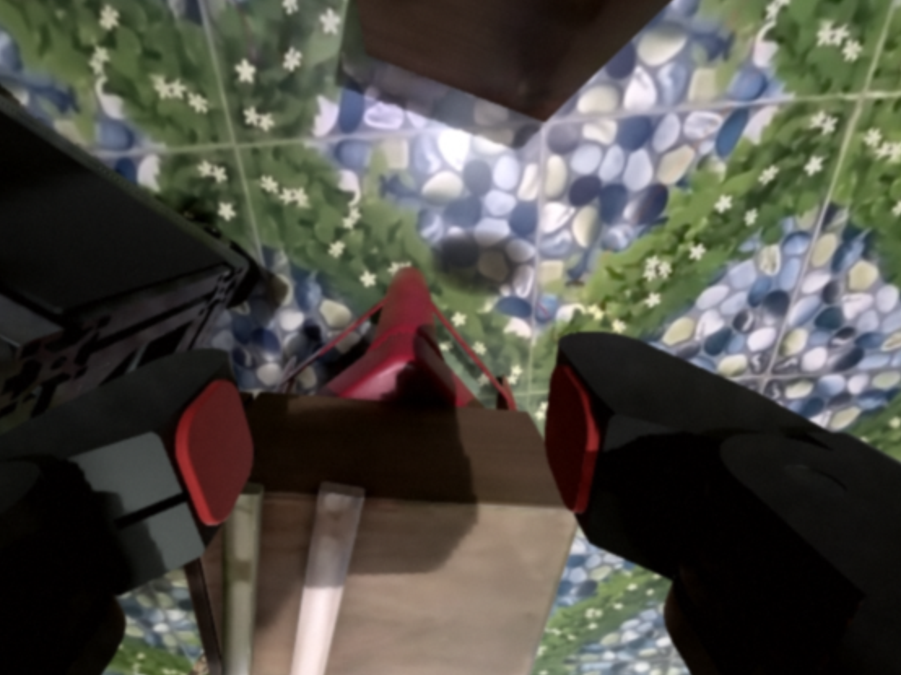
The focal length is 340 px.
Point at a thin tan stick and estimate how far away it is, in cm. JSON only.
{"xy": [248, 506], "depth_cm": 17.8}
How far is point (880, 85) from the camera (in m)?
0.431
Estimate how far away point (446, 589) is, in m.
0.218
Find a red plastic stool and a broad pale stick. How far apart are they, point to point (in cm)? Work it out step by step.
Red plastic stool: pixel (391, 357), depth ~ 27.9 cm
Broad pale stick: pixel (330, 514), depth ~ 18.3 cm
Difference across the image ~ 8.3 cm
Depth difference = 27.9 - 18.3 = 9.6 cm
Total distance = sqrt(difference across the image**2 + depth difference**2) = sqrt(8.3**2 + 9.6**2) = 12.7 cm
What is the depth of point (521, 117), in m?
0.438
